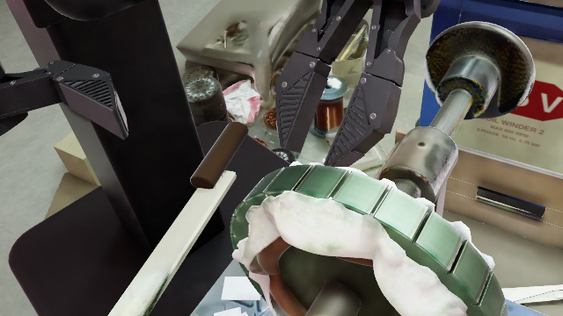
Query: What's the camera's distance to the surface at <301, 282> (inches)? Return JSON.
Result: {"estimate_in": 7.3}
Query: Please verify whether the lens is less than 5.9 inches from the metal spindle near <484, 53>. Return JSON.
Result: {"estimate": false}
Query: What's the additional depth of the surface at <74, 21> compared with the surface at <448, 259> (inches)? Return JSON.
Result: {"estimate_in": 18.6}
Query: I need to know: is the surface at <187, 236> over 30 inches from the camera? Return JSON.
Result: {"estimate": false}
